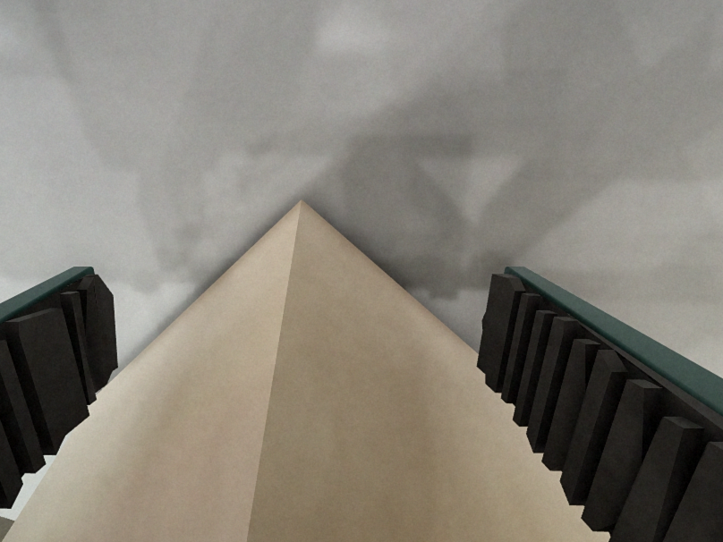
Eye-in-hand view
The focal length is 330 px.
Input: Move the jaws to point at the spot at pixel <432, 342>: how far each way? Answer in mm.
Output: 34 mm to the right and 13 mm down
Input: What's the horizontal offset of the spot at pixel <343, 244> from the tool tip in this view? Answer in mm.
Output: 10 mm to the right
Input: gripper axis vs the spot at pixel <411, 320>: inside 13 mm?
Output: nope
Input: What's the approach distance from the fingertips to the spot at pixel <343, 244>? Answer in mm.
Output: 15 mm
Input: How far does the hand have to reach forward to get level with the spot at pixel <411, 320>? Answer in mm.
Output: 11 mm
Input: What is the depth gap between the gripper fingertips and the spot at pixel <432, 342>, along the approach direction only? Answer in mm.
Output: 10 mm
